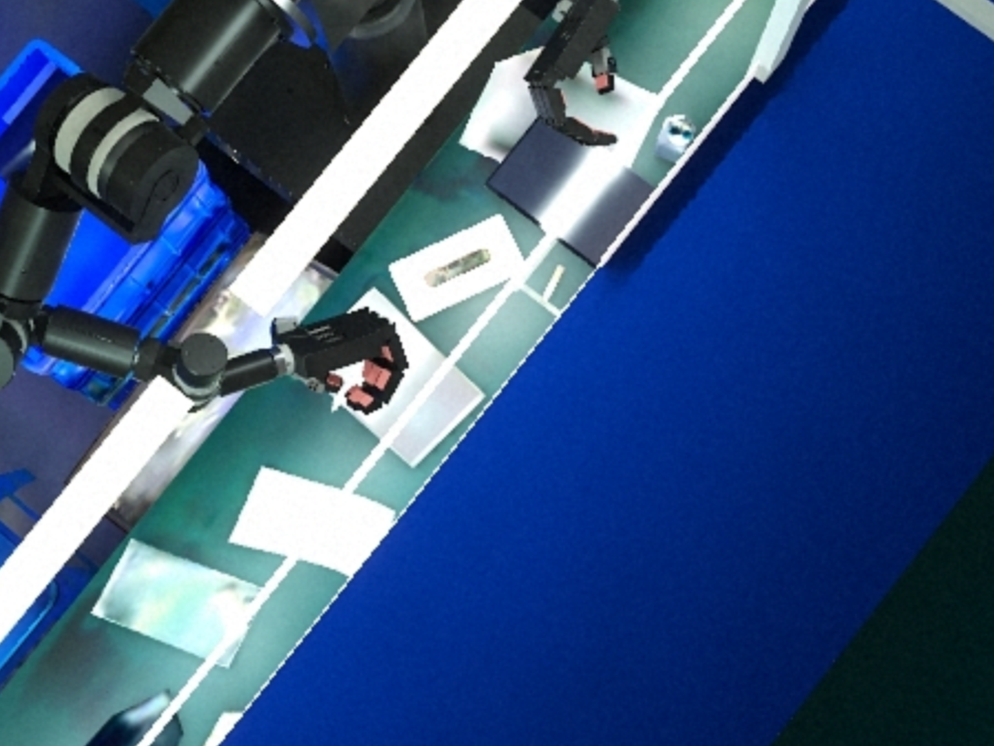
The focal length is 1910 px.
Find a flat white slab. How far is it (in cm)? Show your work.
Pixel: (473, 252)
Endpoints: (402, 293), (514, 241)
Size in pixels = sqrt((514 - 402)**2 + (293 - 241)**2) = 123 px
True size ~ 19.7 cm
Distance = focal length * true size / size in pixels = 1910 * 19.7 / 123 = 305.9 cm
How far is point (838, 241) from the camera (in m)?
2.64
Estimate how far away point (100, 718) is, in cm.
300.1
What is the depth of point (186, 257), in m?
3.21
